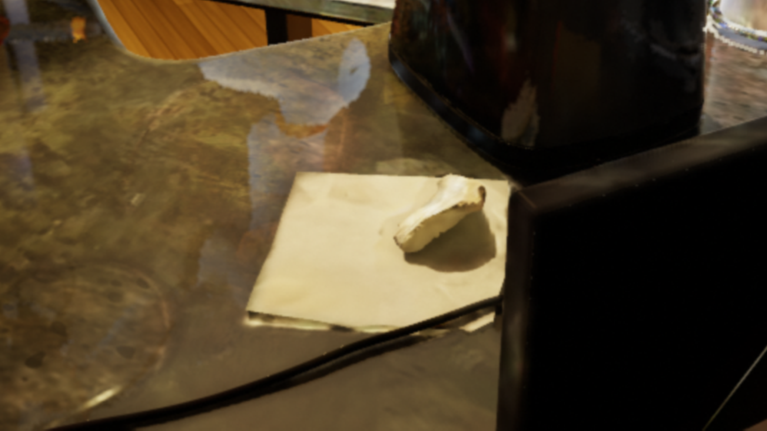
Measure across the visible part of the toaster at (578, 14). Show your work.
Physical size ~ 25.0 cm
Edges: (393, 14), (706, 14)
Apparent size = 706 - 393 = 313 px
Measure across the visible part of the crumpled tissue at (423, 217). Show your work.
Physical size ~ 6.6 cm
Edges: (393, 238), (478, 181)
Apparent size = sqrt((478 - 393)**2 + (238 - 181)**2) = 102 px
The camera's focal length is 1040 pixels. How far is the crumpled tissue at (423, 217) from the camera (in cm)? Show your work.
Depth = focal length * physical size / apparent size = 1040 * 6.6 / 102 = 67.3 cm
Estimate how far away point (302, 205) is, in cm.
69.6
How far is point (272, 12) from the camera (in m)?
1.434
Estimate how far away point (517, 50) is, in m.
0.704
